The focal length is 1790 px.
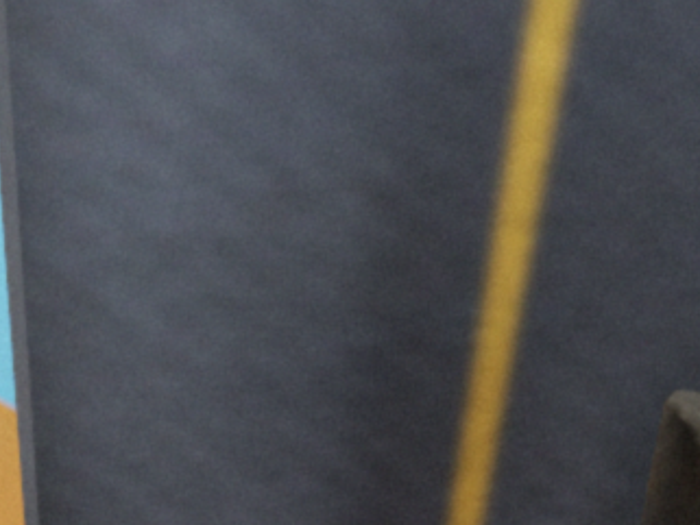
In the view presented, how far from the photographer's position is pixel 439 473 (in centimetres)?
11.9

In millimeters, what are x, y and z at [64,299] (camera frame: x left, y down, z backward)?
(17, 2, -107)

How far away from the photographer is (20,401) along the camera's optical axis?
0.373 ft

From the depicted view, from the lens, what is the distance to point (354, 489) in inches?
4.70

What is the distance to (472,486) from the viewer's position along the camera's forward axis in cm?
12.0

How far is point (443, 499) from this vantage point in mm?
121

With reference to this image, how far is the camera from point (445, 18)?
96 mm

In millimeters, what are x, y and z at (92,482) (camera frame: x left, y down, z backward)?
(17, 15, -117)

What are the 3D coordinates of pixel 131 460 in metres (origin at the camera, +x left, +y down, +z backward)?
(0.014, 0.013, -0.116)

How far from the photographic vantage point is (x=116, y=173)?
101 millimetres

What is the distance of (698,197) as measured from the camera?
0.346 feet

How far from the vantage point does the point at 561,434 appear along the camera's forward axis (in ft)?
0.385
